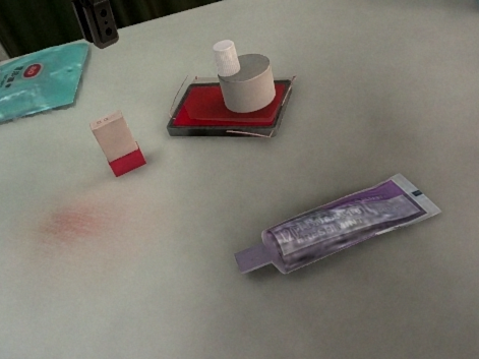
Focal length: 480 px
### How about the stamp, does it exceed 8 cm across? (yes/no)
No.

### How far back from the lens is the stamp? Use cm. No need to be exact.
Around 48 cm.

### Can you estimate how long the purple toothpaste tube at pixel 373,202 is? Use cm. No need to be exact.
Around 16 cm.

### What is the longest dimension of the stamp? Use cm. No need to be exact.
Around 7 cm.

### What's the distance between the stamp at pixel 105,133 and the grey cylinder at pixel 247,90? Use cm. No need to be exact.
Around 15 cm.

